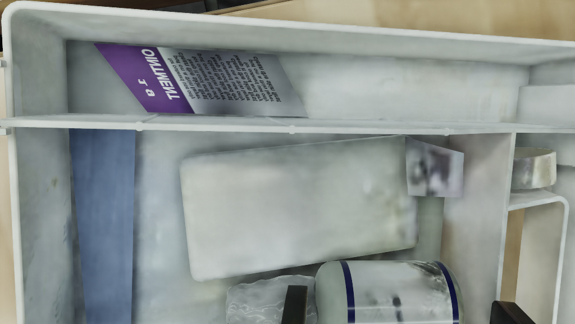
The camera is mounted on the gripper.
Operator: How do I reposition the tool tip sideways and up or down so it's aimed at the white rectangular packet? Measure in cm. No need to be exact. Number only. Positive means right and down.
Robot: -5, -4
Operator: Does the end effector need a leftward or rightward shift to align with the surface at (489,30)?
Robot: right
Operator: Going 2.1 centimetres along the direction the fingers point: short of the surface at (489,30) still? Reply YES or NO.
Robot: YES
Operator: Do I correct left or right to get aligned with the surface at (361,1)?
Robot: left
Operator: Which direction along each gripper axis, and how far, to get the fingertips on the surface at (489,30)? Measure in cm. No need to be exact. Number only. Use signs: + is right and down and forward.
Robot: 5, -11, 5
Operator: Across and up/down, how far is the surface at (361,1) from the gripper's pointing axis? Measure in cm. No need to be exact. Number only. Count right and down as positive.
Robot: -1, -12
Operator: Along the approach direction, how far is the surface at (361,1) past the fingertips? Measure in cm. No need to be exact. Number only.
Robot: 3
